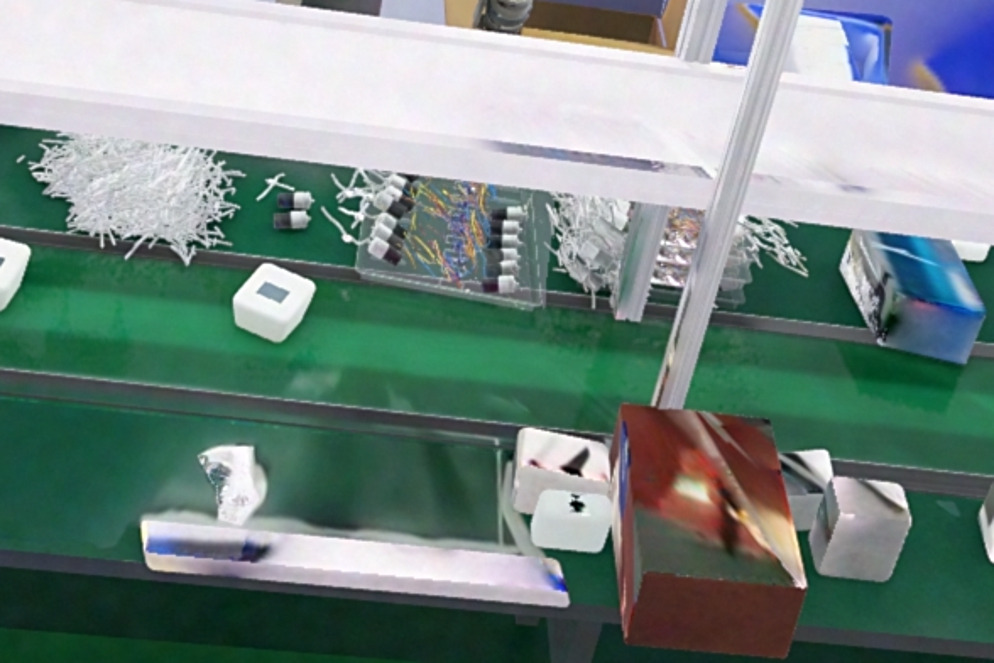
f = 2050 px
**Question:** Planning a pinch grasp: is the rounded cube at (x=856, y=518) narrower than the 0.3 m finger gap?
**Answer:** yep

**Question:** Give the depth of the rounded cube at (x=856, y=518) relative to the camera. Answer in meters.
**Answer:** 2.85 m

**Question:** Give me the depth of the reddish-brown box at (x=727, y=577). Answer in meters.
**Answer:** 2.68 m

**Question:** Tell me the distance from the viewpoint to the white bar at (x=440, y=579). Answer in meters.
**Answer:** 2.72 m

